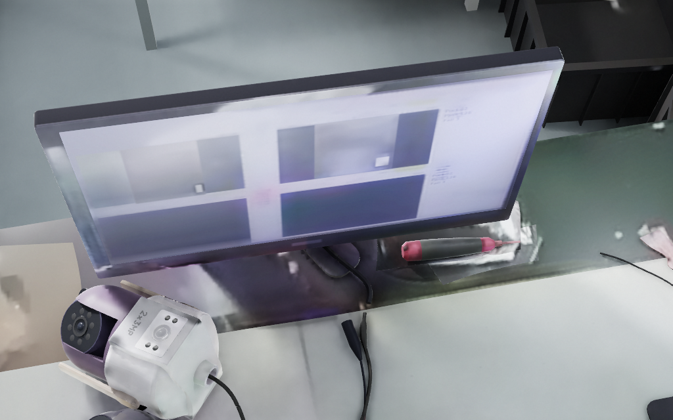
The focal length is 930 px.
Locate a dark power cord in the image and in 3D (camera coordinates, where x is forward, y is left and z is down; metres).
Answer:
[361,336], at (1.225, -0.033, 0.166)

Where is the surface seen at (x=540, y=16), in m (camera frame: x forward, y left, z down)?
(2.512, -0.549, -0.521)

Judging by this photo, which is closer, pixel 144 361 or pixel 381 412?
pixel 144 361

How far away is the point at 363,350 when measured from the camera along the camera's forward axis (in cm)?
122.6

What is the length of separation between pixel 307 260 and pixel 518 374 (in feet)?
1.06

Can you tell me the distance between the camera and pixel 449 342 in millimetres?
1235

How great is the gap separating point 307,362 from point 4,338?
0.40m

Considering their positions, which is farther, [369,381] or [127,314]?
[369,381]

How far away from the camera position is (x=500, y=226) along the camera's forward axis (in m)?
1.33

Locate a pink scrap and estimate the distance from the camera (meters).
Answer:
(660, 239), 1.320 meters

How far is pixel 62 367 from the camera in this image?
114.3cm

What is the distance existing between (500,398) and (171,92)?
56.03 inches

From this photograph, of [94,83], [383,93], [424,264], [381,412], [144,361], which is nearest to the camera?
[383,93]

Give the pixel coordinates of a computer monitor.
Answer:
(183,191)

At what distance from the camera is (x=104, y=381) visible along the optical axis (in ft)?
3.92

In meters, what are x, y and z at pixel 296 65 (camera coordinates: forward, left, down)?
(2.409, 0.104, -0.372)

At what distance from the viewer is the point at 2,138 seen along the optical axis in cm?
227.0

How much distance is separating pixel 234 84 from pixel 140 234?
1.30 m

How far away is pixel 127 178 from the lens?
1019 millimetres

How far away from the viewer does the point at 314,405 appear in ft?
3.89
